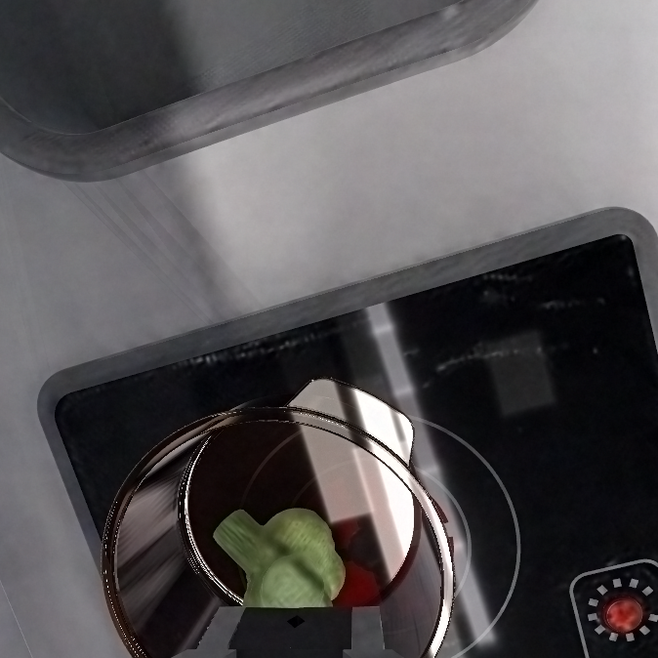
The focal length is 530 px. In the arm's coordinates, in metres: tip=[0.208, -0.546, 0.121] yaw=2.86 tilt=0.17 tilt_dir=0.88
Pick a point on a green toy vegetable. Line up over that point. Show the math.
Green toy vegetable: at (286, 561)
Where the gripper would land: (335, 499)
Gap right in the picture ~ -0.011 m
Gap up in the picture ~ -0.006 m
Picture right, in the arm's axes = (cos(yaw), sin(yaw)) = (cos(2.86), sin(2.86)) = (-0.961, 0.278)
Picture up, in the arm's axes = (-sin(yaw), cos(yaw)) = (-0.278, -0.961)
Move = gap right * picture right + gap up * picture up = -0.011 * (-0.961, 0.278) + (-0.006) * (-0.278, -0.961) = (0.012, 0.003) m
New position = tip + move = (0.208, -0.546) + (0.012, 0.003) = (0.220, -0.543) m
Distance to move = sqrt(0.012**2 + 0.003**2) = 0.012 m
Already lined up (within 0.02 m)? 0.012 < 0.02, so yes
